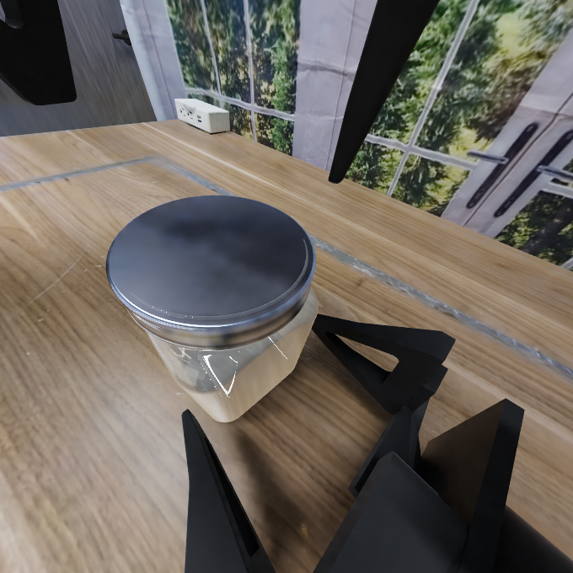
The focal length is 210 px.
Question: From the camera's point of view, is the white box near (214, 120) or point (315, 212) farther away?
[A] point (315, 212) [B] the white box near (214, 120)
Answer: B

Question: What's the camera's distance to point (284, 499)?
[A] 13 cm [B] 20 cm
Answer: A

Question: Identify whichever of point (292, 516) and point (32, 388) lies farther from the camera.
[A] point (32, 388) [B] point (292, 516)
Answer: A

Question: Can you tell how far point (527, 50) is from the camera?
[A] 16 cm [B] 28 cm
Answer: B

